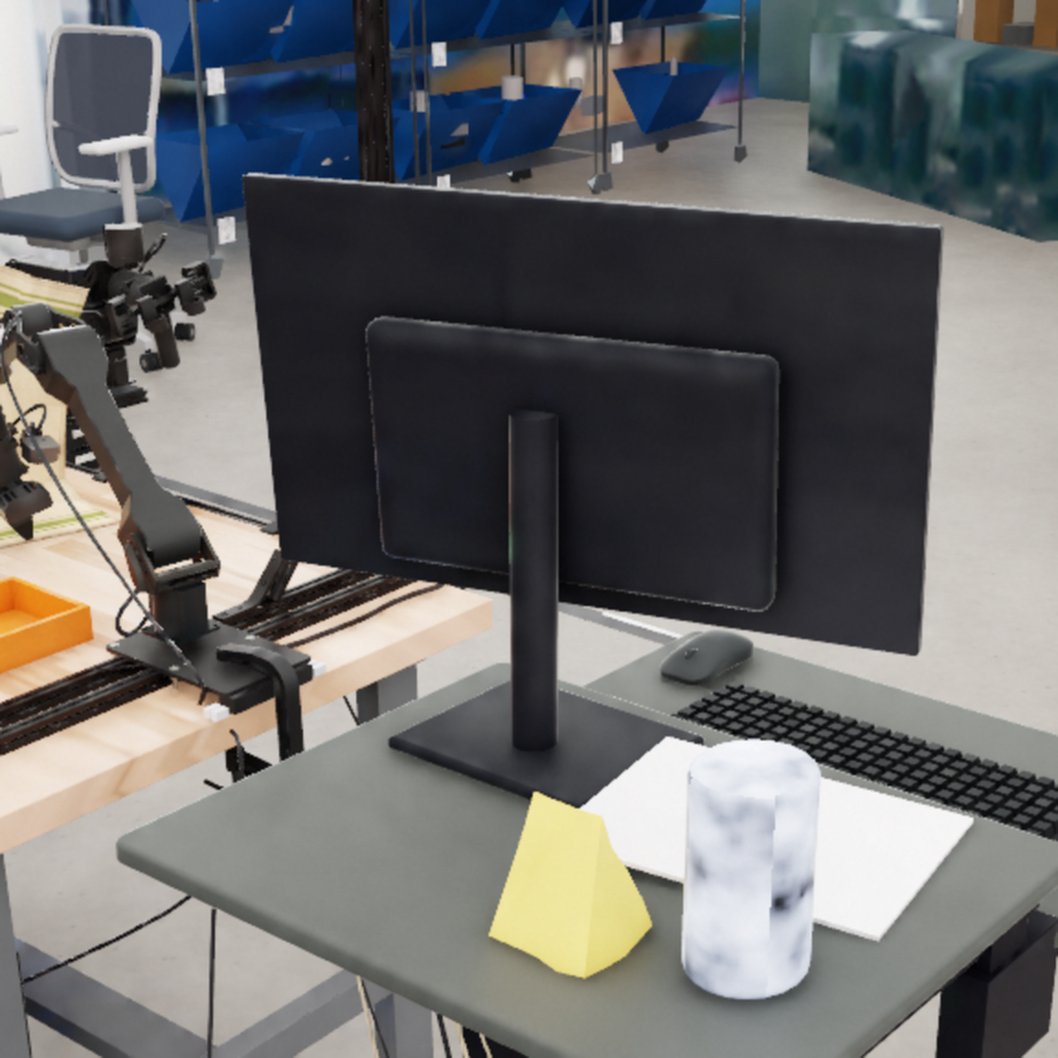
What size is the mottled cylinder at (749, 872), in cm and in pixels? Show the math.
Real size ≈ 17.8 cm
Edge pixels: (744, 999), (755, 740)
Apparent size = √((755 − 744)² + (999 − 740)²) = 259 px
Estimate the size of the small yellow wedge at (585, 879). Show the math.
Real size ≈ 11.6 cm
Edge pixels: (557, 971), (604, 822)
Apparent size = √((604 − 557)² + (971 − 822)²) = 156 px
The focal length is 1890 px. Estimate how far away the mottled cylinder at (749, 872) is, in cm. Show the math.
Distance from the camera = focal length × real size / apparent size = 1890 × 17.8 / 259 = 129.9 cm
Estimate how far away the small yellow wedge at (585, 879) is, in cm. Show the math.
Distance from the camera = focal length × real size / apparent size = 1890 × 11.6 / 156 = 140.5 cm
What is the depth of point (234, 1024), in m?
2.918
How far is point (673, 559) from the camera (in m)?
1.562
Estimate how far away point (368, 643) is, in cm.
222.1
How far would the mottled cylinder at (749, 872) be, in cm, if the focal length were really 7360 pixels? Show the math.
Distance from the camera = focal length × real size / apparent size = 7360 × 17.8 / 259 = 505.8 cm
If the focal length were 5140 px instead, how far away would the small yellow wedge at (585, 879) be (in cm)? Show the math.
Distance from the camera = focal length × real size / apparent size = 5140 × 11.6 / 156 = 382.2 cm
